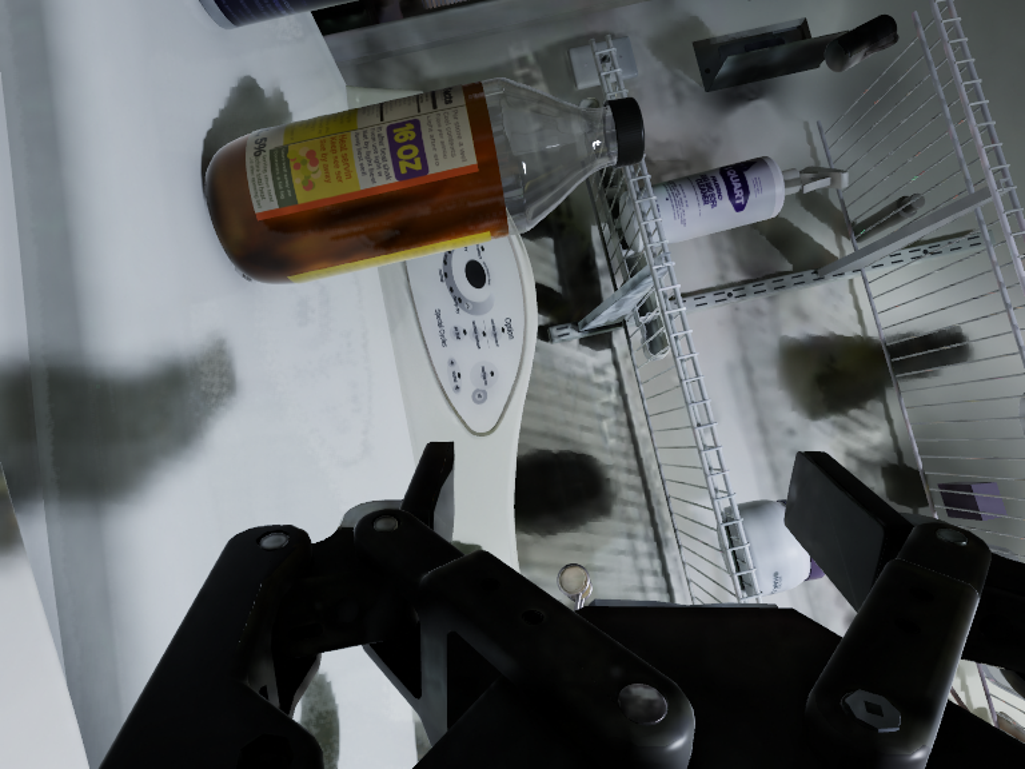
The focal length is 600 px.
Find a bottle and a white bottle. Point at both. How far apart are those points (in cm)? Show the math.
Bottle: pixel (353, 200), depth: about 25.1 cm
White bottle: pixel (764, 199), depth: about 78.3 cm
Difference in the image plane: about 42.5 cm
Depth difference = 78.3 - 25.1 = 53.2 cm
Straight-line distance = sqrt(difference in the image plane^2 + depth difference^2) = sqrt(42.5^2 + 53.2^2) = 68.1 cm
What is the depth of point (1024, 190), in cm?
98.7
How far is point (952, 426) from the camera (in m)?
0.952
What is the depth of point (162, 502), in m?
0.182
